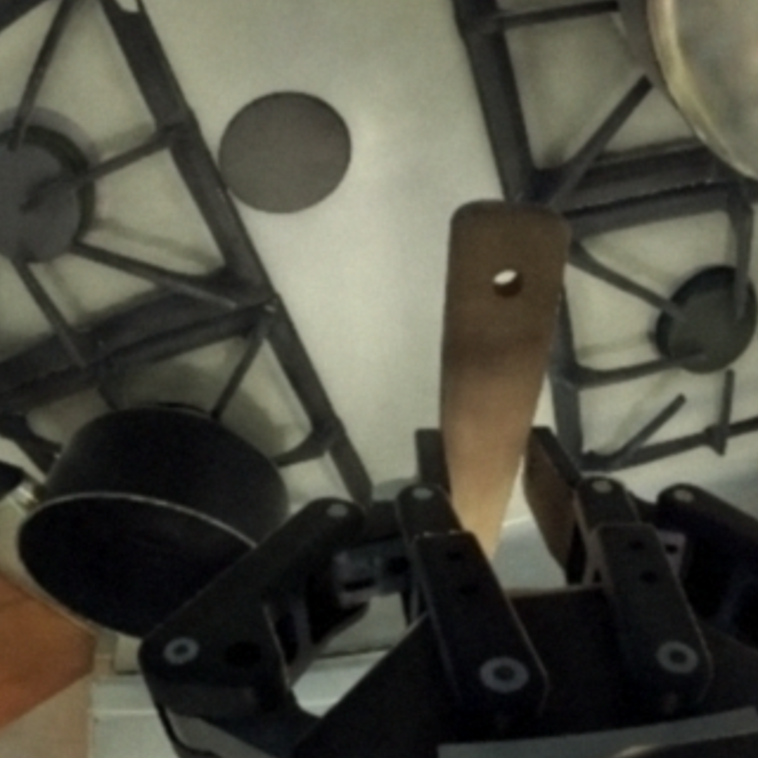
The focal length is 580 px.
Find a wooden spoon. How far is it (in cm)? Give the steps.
Location: (489, 418)
Edges: (441, 372), (542, 384)
Size in the image = sqrt((542 - 441)^2 + (384 - 372)^2) = 102 px
Actual size: about 2.7 cm
Depth = focal length * actual size / size in the image = 580 * 2.7 / 102 = 15.4 cm
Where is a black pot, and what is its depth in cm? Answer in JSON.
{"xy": [95, 545], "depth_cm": 41.7}
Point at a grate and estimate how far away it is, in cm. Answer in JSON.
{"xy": [572, 432], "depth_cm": 41.3}
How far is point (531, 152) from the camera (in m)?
0.28
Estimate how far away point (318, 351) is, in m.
0.36
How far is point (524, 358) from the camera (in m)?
0.14
